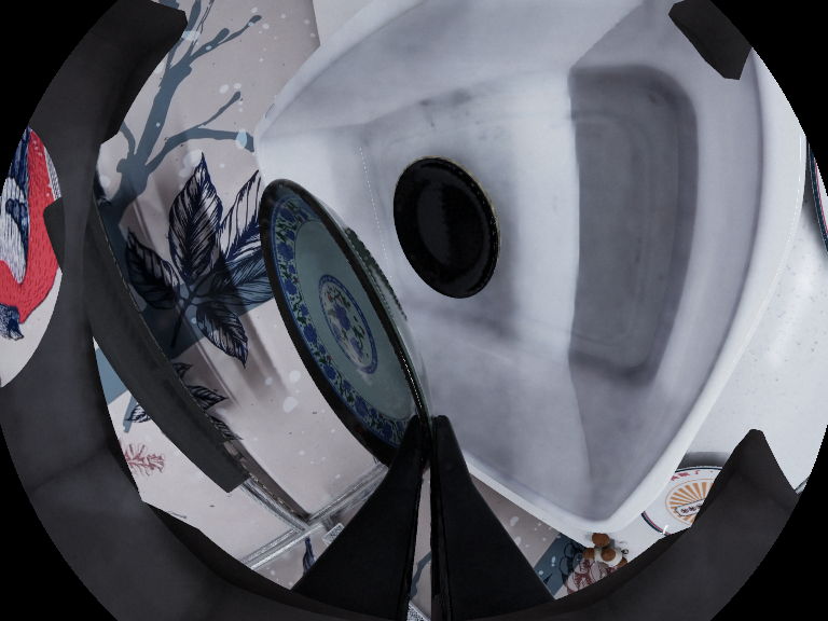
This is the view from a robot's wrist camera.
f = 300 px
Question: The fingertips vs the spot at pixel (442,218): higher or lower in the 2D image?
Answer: lower

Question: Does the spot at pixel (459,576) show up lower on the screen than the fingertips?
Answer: yes

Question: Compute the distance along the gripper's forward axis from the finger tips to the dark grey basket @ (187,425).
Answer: 5.9 centimetres

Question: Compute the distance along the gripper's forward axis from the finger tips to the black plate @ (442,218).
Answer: 24.7 centimetres

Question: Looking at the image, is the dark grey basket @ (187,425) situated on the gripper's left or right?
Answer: left

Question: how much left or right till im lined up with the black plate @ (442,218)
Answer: right: 1.2 centimetres

